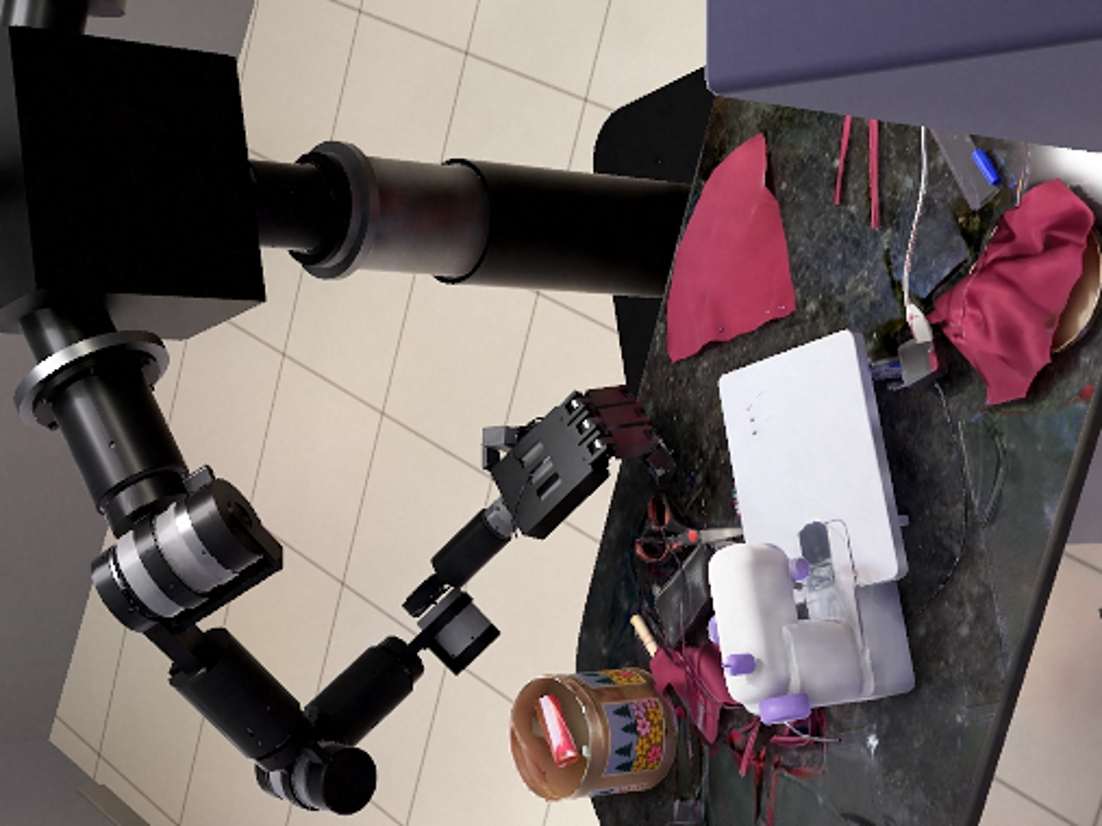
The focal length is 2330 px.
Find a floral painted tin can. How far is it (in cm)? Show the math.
Pixel: (631, 764)
Edge pixels: (509, 741), (678, 728)
Size in pixels = √((678 − 509)² + (741 − 728)²) = 169 px
Real size ≈ 20.0 cm
Distance from the camera = focal length × real size ÷ size in pixels = 2330 × 20.0 ÷ 169 = 275.7 cm
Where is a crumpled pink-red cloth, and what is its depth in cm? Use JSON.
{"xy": [1016, 329], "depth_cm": 234.7}
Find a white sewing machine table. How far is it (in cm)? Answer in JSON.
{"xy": [850, 479], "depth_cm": 245.1}
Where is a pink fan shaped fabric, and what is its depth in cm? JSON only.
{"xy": [727, 281], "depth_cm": 268.0}
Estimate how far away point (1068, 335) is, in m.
2.335
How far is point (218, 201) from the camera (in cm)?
255.4
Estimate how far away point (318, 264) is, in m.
2.738
